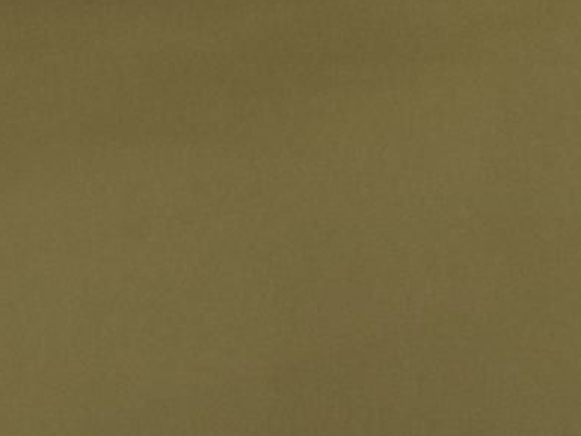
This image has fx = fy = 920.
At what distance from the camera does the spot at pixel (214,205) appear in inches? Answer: 2.2 inches.
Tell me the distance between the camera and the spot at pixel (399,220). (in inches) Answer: 2.2 inches.
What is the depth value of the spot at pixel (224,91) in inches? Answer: 2.3 inches.
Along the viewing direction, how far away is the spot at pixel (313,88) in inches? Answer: 2.3 inches.
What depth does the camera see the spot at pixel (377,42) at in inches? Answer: 2.3 inches.
